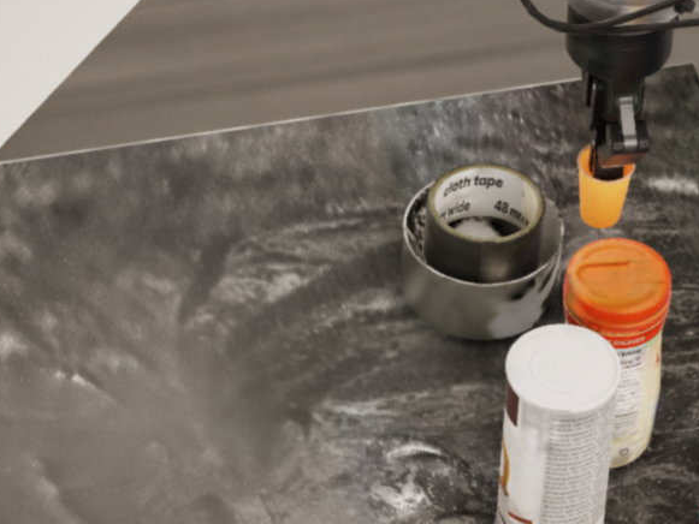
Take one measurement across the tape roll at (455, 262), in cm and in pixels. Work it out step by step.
Actual size ≈ 8.6 cm
Edge pixels: (425, 218), (543, 228)
Apparent size = sqrt((543 - 425)^2 + (228 - 218)^2) = 118 px
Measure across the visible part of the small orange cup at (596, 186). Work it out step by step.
Actual size ≈ 3.5 cm
Edge pixels: (578, 181), (625, 196)
Apparent size = sqrt((625 - 578)^2 + (196 - 181)^2) = 49 px
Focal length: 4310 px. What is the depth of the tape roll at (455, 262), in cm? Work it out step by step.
Distance = focal length * actual size / apparent size = 4310 * 8.6 / 118 = 314.1 cm
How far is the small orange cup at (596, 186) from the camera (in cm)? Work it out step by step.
Distance = focal length * actual size / apparent size = 4310 * 3.5 / 49 = 307.9 cm
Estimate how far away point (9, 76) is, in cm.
147.2
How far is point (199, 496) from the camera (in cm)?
304.8
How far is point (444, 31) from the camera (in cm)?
481.7
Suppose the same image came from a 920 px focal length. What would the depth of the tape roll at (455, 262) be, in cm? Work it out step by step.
Distance = focal length * actual size / apparent size = 920 * 8.6 / 118 = 67.1 cm
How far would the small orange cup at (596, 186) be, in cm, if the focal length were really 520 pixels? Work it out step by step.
Distance = focal length * actual size / apparent size = 520 * 3.5 / 49 = 37.1 cm
